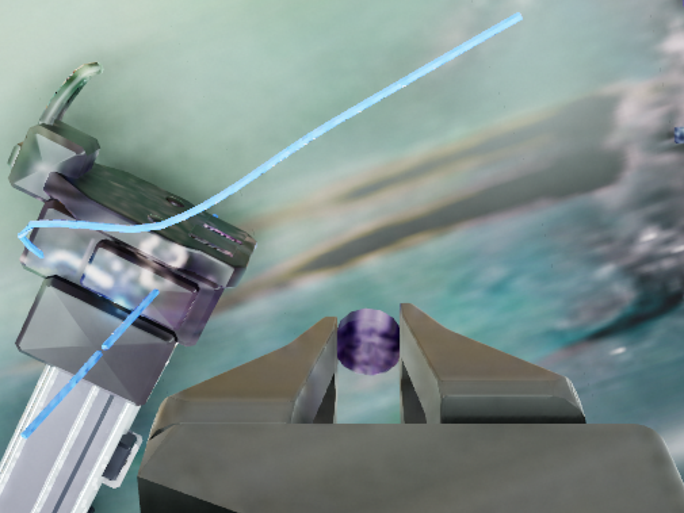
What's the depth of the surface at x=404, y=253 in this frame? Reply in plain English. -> Looks like 13 in.
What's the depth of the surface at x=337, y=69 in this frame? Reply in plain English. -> Looks like 12 in.
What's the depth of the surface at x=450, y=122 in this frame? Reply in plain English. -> Looks like 12 in.
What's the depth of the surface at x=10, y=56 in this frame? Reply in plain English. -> Looks like 12 in.
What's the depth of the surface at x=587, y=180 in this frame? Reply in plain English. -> Looks like 12 in.
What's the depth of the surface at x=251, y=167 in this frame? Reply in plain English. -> Looks like 13 in.
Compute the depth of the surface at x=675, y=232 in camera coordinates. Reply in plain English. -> The depth is 13 in.
